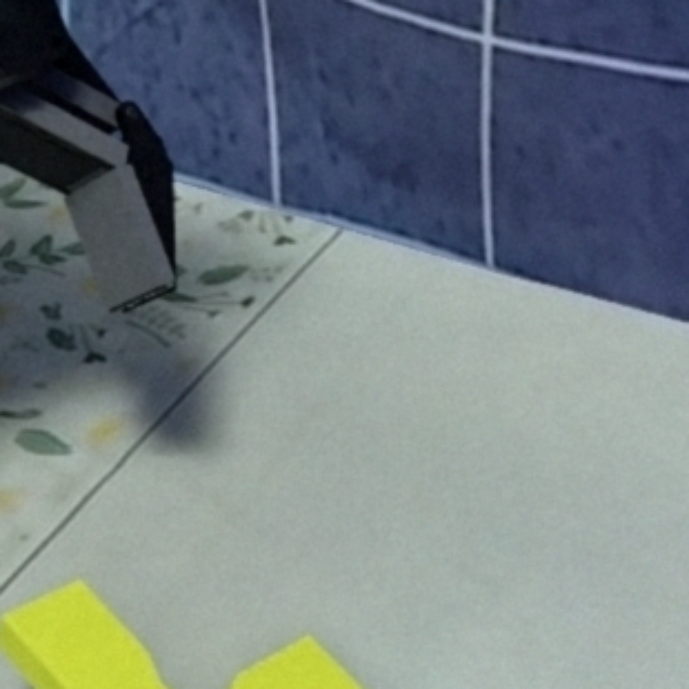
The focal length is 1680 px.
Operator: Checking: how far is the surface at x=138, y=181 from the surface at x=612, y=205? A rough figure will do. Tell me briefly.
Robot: Just about 0.22m.
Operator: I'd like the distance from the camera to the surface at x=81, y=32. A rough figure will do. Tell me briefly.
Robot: 0.75m or so.
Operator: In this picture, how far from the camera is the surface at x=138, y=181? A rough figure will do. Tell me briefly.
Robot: Maybe 0.49m.
